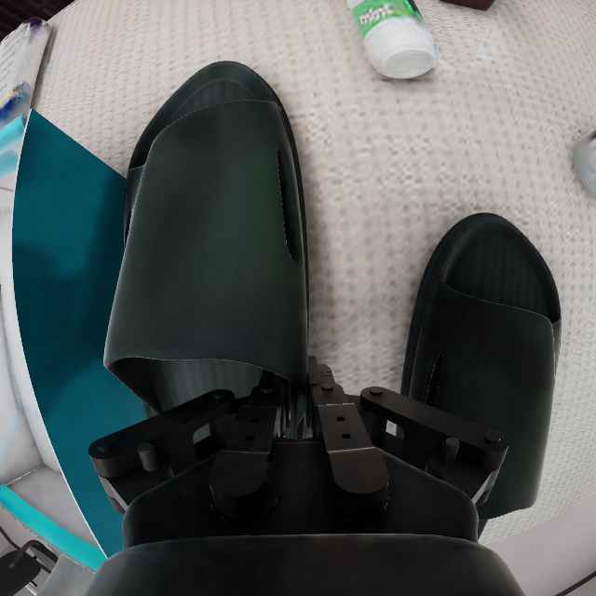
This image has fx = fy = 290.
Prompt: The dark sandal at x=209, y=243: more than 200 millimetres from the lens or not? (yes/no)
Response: No

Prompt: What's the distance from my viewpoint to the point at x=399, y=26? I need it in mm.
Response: 102 millimetres

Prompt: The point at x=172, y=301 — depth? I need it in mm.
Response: 100 millimetres

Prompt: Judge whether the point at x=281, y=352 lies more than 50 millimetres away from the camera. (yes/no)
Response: Yes

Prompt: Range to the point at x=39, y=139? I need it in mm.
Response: 81 millimetres

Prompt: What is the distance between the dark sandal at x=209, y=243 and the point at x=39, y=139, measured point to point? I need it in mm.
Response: 99 millimetres

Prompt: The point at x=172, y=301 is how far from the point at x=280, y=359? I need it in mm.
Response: 46 millimetres

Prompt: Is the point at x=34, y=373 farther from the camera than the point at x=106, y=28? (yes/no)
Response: No

